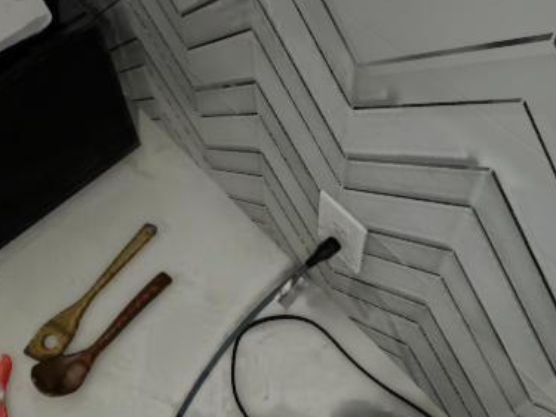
[INFO] the dark wooden spoon @ (55, 385) z-depth: 998 mm
[INFO] sensor-to-red spoon @ (6, 370) distance: 1031 mm
[INFO] real distance the red spoon @ (6, 370) to the light wooden utensil @ (55, 327): 102 mm
[INFO] sensor-to-light wooden utensil @ (55, 327) distance: 1061 mm
[INFO] the dark wooden spoon @ (55, 385) to the power cable @ (286, 296) dist: 407 mm
[INFO] the power cable @ (286, 296) vs pixel (171, 386) farther: pixel (171, 386)
[INFO] point-to-point distance the wall outlet @ (334, 217)–pixel (396, 67): 308 mm
